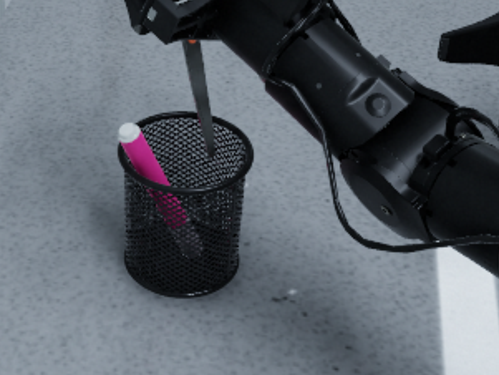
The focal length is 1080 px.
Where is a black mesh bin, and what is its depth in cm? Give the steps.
Location: (173, 279)
Opposite edges: (185, 111), (185, 298)
Size in pixels = 298 - 111 = 187 px
True size ≈ 13.2 cm
Depth = focal length * true size / size in pixels = 1080 * 13.2 / 187 = 76.2 cm
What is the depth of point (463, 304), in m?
0.752
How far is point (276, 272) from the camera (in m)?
0.778
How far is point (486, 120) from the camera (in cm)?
51.6
